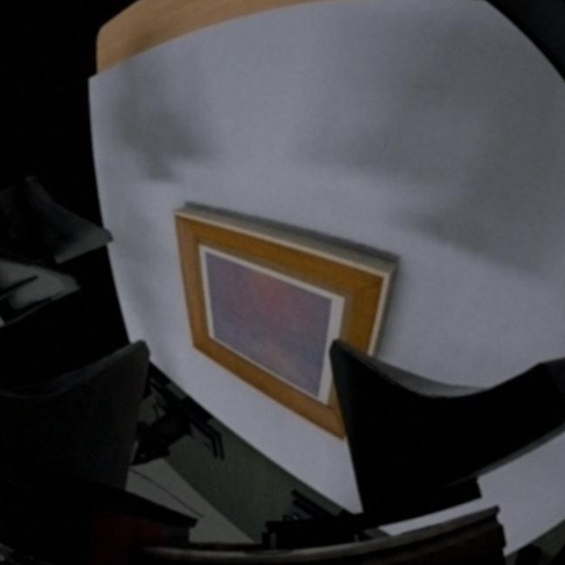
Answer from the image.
**Out of point (452, 158) and point (244, 397), which one is the farther away?**
Point (244, 397) is more distant.

**Work out how far point (282, 67) is from the camera's viewpoint. I need it in mm.**
Somewhere near 210 mm.

**I'd like the distance from the camera to point (372, 373). I need it in mm.**
Approximately 101 mm.

**Give me the depth of point (447, 172). I need it in mm.**
172 mm.

**Compute the depth of point (194, 138) in camera coordinates. I need it in mm.**
It's about 298 mm away.

**Give me the range from the camera to point (196, 380). I need it in mm.**
It's roughly 510 mm from the lens.

**Calculate the distance from point (452, 158) to point (372, 373). I need it in mm.**
145 mm

**How far would I have to move to get from point (447, 172) to point (244, 397) in a straight line in mm?**
approx 375 mm

